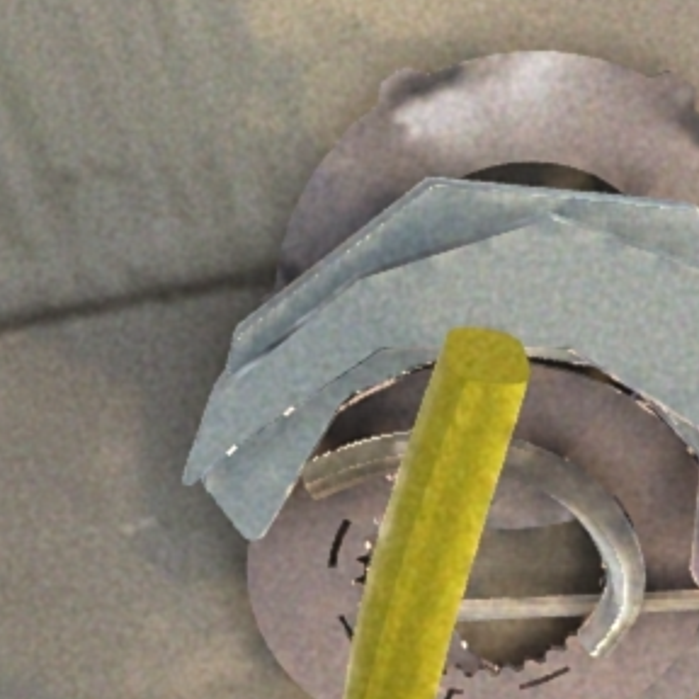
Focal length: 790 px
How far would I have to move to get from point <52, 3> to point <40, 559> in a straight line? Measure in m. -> Roughly 0.123 m
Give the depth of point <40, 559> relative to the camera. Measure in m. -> Roughly 0.195 m
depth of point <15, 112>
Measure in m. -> Roughly 0.159 m
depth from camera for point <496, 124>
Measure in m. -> Roughly 0.151 m
